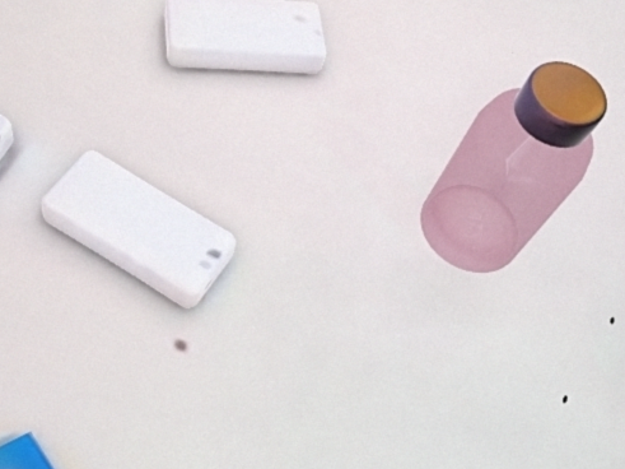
what's the real distance the point at (383, 264) to the point at (295, 265)
Roughly is fine.
Answer: 8 cm
How much distance separates the camera from the point at (74, 266)? Roughly is fine.
Answer: 67 cm
Could you estimate how far the point at (233, 255) is from the camera? Roughly is fine.
Answer: 71 cm
